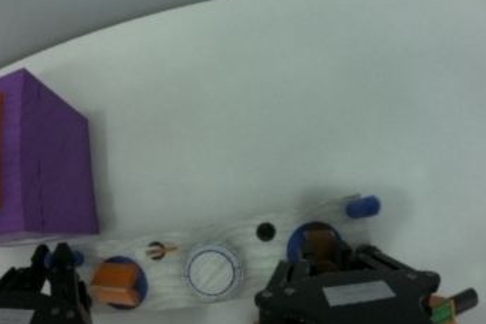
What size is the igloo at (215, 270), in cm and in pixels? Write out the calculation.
Physical size ≈ 3.6 cm
Opposite edges: (184, 277), (241, 265)
Apparent size = √((241 − 184)² + (277 − 265)²) = 58 px
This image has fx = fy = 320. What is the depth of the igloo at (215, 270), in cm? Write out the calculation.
Distance from the camera = focal length × physical size ÷ apparent size = 320 × 3.6 ÷ 58 = 19.9 cm
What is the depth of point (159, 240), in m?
0.216
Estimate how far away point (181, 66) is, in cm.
30.0
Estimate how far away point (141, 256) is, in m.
0.168
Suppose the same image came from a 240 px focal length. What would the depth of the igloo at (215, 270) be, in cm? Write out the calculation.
Distance from the camera = focal length × physical size ÷ apparent size = 240 × 3.6 ÷ 58 = 14.9 cm
